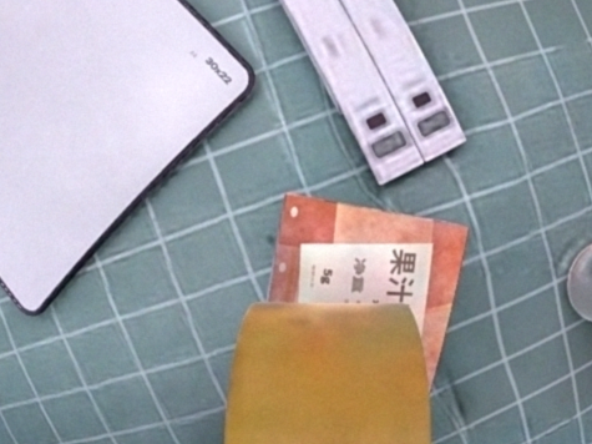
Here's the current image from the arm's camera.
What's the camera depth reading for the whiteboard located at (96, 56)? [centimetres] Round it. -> Roughly 25 centimetres.
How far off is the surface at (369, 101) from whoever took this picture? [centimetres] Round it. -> 24 centimetres.
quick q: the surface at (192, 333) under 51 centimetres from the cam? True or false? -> True.
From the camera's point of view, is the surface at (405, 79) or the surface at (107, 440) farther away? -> That's the surface at (107, 440).
